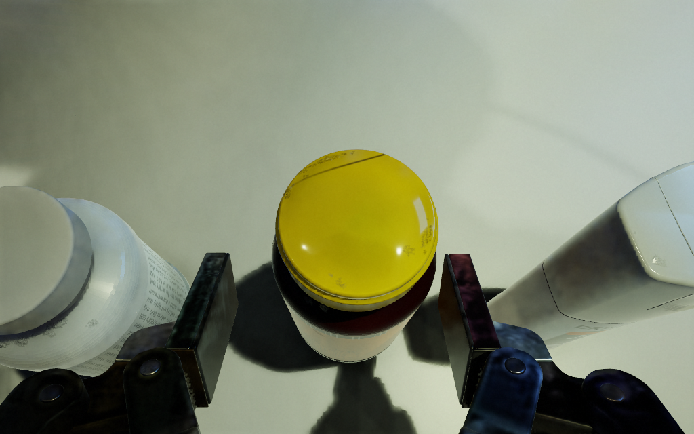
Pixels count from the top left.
### Which one is closer to the lens, point x=341, y=124 or point x=207, y=358, in this image? Reply in plain English.
Point x=207, y=358, it seems.

### Work out how far point x=516, y=208 is from the camera's viewpoint. (in centimeters) No need to be exact. Reply in plain English.
Around 24 cm.

### From the camera, how far is point x=460, y=354? (in centimeters) No need to be exact. Reply in plain English.
The depth is 12 cm.

### Need to know if point x=672, y=67 is further from the camera than point x=321, y=264.
yes

